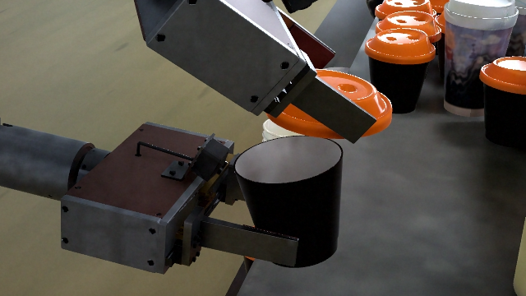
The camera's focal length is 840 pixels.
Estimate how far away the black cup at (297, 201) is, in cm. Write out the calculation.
True size ≈ 7.0 cm
Endpoints: (245, 199), (340, 203)
Size in pixels = √((340 - 245)² + (203 - 199)²) = 95 px
Depth = focal length × true size / size in pixels = 840 × 7.0 / 95 = 61.9 cm
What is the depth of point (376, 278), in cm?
73.9
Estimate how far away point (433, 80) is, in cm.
119.9
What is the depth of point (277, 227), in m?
0.608
